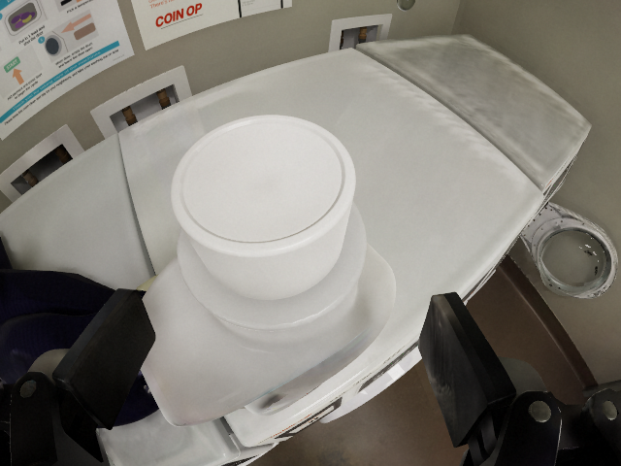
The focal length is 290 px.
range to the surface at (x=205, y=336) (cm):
10.2
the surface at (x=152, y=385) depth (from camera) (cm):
11.1
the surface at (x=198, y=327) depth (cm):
10.4
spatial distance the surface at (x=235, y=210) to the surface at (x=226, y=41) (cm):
79.5
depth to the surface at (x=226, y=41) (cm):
63.4
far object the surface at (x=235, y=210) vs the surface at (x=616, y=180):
surface at (x=616, y=180)
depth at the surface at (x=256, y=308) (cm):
7.7
